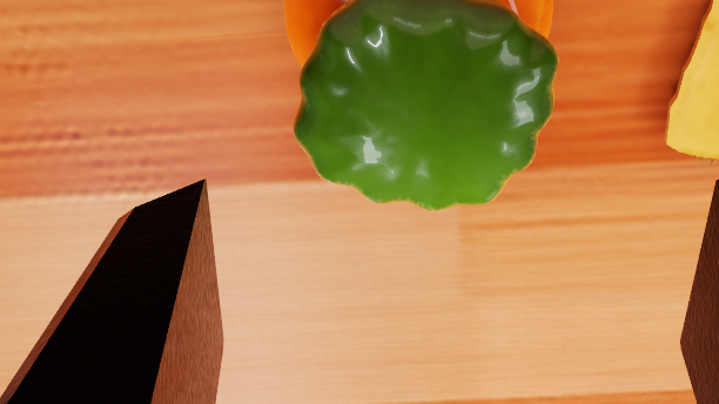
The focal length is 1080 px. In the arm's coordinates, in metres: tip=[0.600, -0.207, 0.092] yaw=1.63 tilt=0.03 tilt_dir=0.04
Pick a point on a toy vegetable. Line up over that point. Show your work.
Toy vegetable: pixel (430, 125)
Spot straight below the gripper: (448, 182)
Gap right in the image ~ -0.002 m
Gap up in the image ~ 0.009 m
Image right, in the arm's axes = (cos(yaw), sin(yaw)) = (cos(1.63), sin(1.63)) = (-0.059, 0.998)
Image up, in the arm's axes = (-sin(yaw), cos(yaw)) = (-0.998, -0.059)
Move = gap right * image right + gap up * image up = -0.002 * (-0.059, 0.998) + 0.009 * (-0.998, -0.059) = (-0.009, -0.003) m
Target = tip + move = (0.600, -0.207) + (-0.009, -0.003) = (0.591, -0.210) m
Length of the move = sqrt((-0.009)**2 + (-0.003)**2) = 0.009 m
Already lined up (within 0.02 m)? 0.009 < 0.02, so yes
